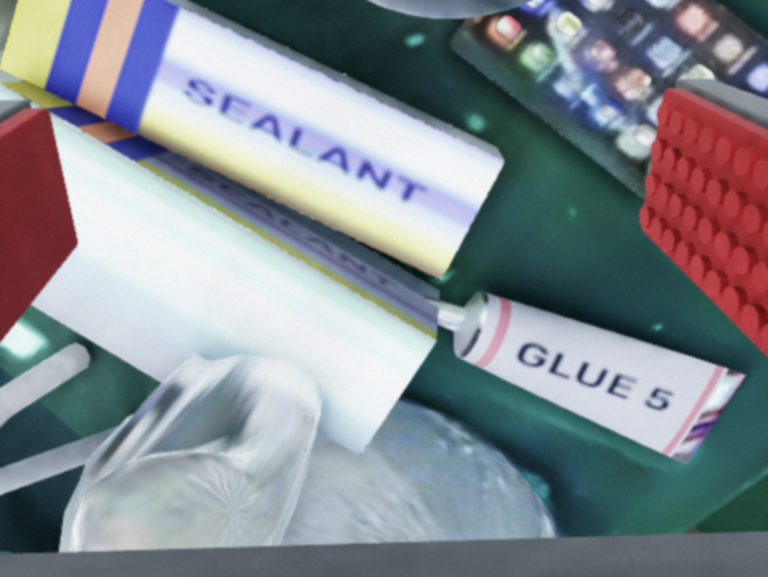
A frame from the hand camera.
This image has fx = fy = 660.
1. Could a parallel gripper set to 0.02 meters close around the white glue tube?
nope
2. Give me the direct distance from the small white yellow box at (364, 145) to the white glue tube at (521, 346). Report lengths in meters.
0.116 meters
3. I need the length of the white glue tube. Report lengths in meters.
0.139 meters
4. What's the camera depth reading for the white glue tube? Report lengths in meters.
0.300 meters
